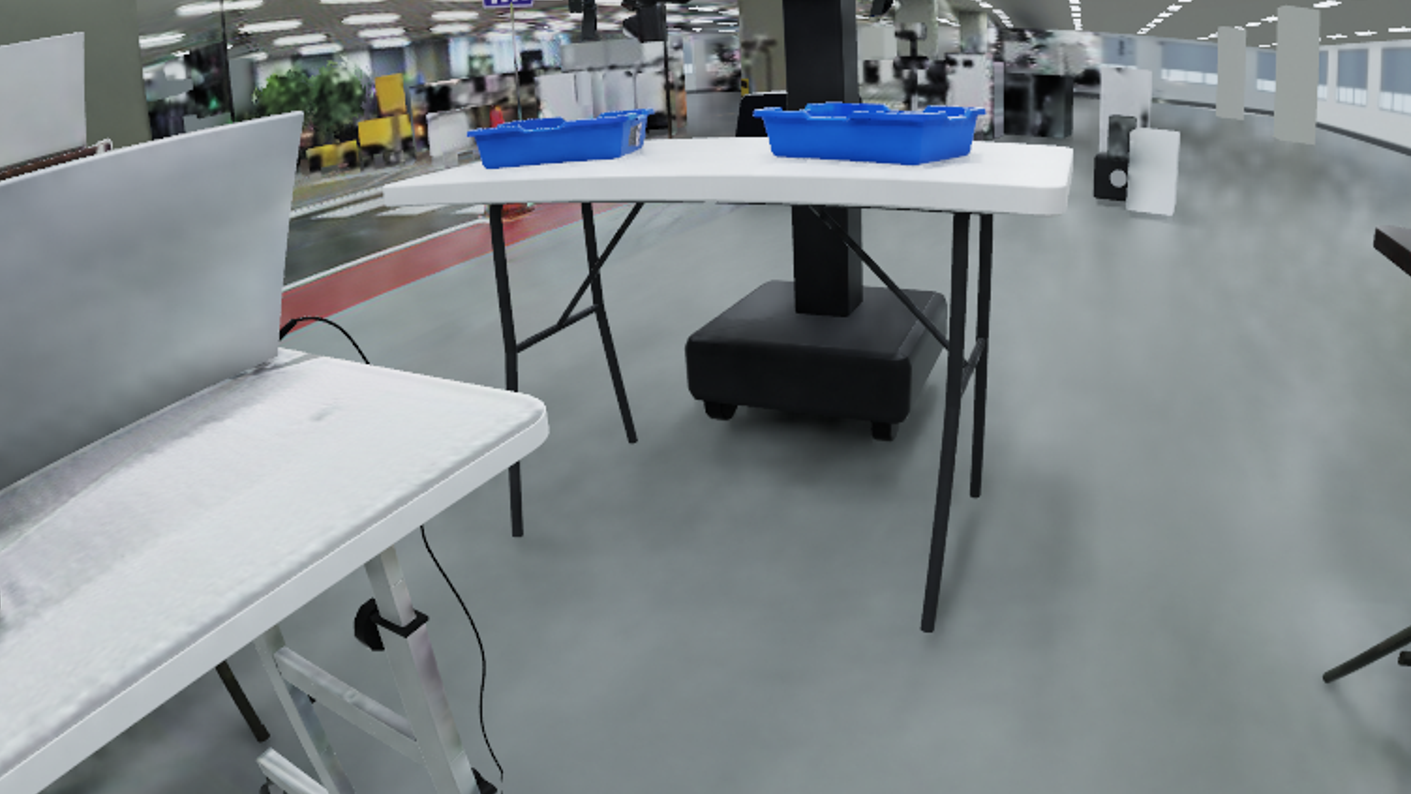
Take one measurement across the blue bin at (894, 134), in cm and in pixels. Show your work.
Real size ≈ 33.1 cm
Endpoints: (765, 130), (973, 137)
Size in the image = √((973 - 765)² + (137 - 130)²) = 208 px
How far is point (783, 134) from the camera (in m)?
1.232
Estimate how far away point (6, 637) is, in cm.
26.7
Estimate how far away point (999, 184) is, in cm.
95.3
